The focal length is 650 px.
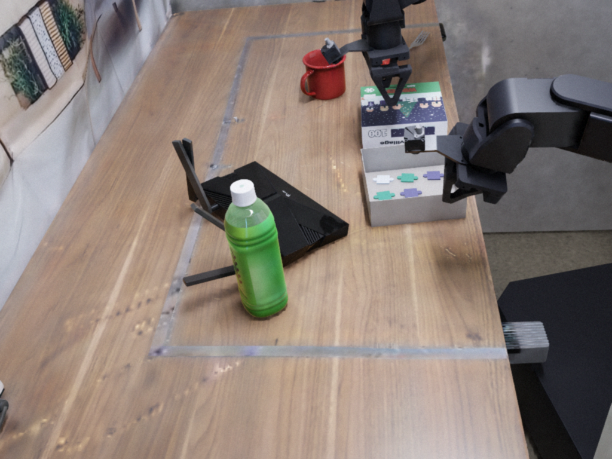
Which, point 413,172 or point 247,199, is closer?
point 247,199

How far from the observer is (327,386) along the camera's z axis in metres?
0.815

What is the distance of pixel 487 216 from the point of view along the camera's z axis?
7.391ft

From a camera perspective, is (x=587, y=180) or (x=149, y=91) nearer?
(x=149, y=91)

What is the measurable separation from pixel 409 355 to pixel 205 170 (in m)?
0.575

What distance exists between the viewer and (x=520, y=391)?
5.449ft

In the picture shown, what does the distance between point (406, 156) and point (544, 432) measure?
835 millimetres

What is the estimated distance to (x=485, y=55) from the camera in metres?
1.889

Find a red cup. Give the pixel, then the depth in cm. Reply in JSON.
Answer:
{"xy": [320, 84], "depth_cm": 135.9}

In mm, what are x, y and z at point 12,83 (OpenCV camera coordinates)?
(-479, -238, 1058)

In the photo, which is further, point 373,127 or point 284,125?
point 284,125

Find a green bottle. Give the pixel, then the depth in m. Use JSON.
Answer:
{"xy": [260, 278], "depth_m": 0.864}

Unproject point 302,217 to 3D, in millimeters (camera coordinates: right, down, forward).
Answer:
(-5, -19, 1036)

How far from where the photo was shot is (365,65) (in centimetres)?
149.3

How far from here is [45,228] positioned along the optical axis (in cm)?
115.2

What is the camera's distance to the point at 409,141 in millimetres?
799

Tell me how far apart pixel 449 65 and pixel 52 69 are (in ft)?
3.870

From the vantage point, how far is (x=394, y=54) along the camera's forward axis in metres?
1.041

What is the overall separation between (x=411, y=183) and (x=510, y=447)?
1.684 feet
